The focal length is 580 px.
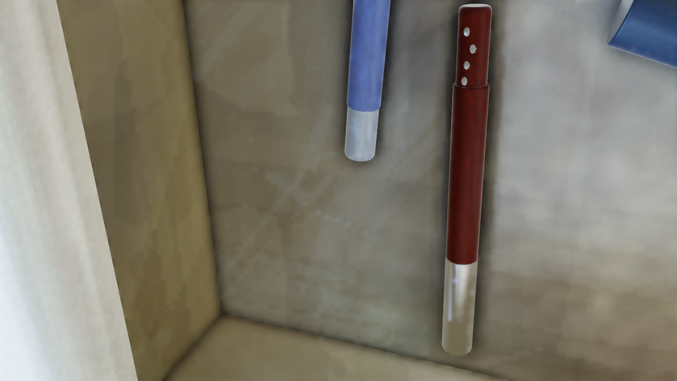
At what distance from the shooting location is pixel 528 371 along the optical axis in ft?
0.746

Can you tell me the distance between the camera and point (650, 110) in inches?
6.84

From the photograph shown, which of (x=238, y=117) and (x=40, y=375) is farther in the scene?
(x=238, y=117)

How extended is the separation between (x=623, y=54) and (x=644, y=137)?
0.089 feet

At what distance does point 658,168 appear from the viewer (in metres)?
0.180

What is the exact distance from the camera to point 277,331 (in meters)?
0.261

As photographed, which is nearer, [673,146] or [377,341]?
[673,146]

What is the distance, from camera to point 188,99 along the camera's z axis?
0.737ft

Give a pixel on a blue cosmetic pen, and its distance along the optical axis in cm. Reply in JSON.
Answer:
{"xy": [365, 42], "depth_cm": 18.3}

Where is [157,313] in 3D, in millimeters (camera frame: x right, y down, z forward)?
(-71, 48, 225)

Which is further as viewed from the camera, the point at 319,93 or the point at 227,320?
the point at 227,320

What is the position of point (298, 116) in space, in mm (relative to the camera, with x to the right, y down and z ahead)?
(-15, -28, 216)

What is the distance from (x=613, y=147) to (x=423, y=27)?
0.234 ft

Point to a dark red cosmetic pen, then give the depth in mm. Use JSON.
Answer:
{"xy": [458, 279], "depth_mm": 207}

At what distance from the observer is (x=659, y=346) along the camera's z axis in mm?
204

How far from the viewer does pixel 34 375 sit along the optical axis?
4.41 inches

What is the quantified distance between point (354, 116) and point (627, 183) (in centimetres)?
9.1

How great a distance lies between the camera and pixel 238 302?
0.876ft

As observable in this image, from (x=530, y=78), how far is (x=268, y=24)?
3.61 inches
